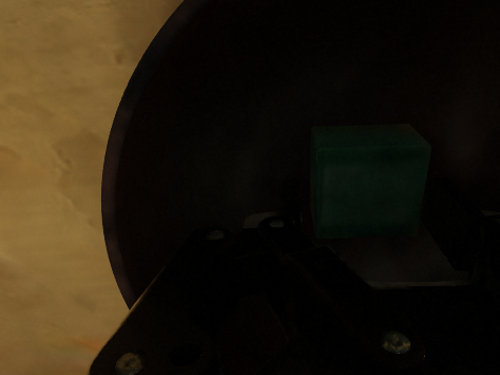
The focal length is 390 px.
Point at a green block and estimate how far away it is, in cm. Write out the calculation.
Location: (382, 202)
Edges: (310, 181), (426, 181)
Apparent span = 426 - 310 = 116 px
Actual span ≈ 4.2 cm
Depth = focal length · actual span / apparent span = 390 · 4.2 / 116 = 14.1 cm
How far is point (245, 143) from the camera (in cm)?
15.4
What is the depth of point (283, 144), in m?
0.160
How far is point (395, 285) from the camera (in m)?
0.097
